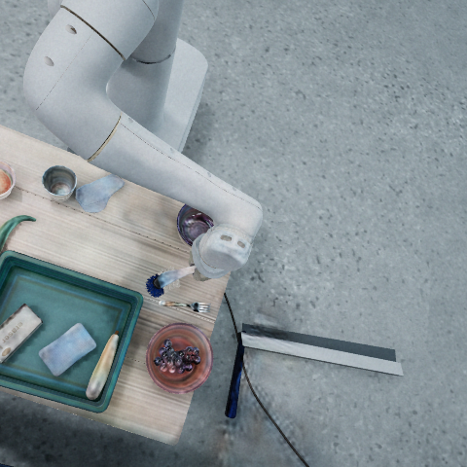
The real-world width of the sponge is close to 67 mm.
